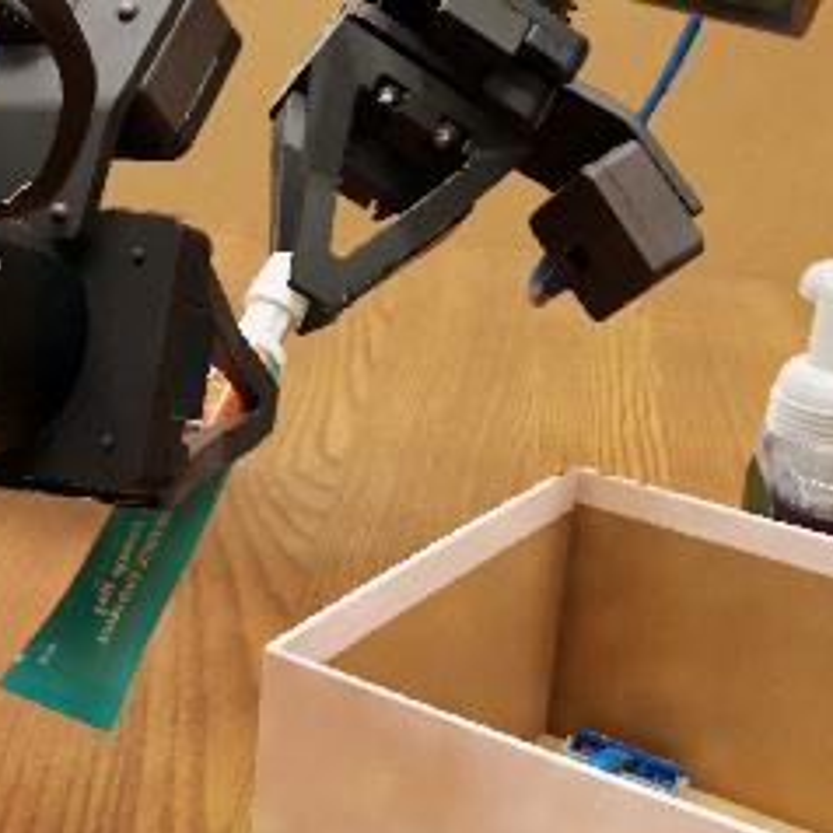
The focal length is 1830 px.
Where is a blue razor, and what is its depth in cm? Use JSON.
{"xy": [617, 754], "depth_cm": 60.8}
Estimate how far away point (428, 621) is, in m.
0.549
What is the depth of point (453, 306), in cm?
117.3
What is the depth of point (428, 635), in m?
0.552
